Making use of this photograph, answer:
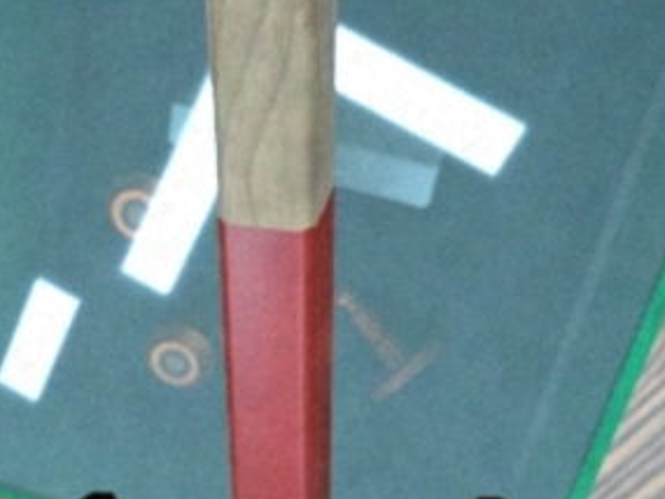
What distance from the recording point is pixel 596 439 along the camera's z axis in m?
0.182

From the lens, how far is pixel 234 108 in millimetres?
133

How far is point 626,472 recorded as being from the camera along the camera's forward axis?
29.8 centimetres

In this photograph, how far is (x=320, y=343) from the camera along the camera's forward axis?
0.161 m

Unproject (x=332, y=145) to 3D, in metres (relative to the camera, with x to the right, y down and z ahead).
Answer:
(0.000, -0.018, 0.151)

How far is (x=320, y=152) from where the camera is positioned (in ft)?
0.463

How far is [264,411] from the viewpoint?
0.530 ft

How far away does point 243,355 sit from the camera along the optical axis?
15.6cm

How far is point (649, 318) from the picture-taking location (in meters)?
0.168

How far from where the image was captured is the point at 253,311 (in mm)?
151

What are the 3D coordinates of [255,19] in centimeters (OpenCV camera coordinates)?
(-1.1, -3.4, 12.6)
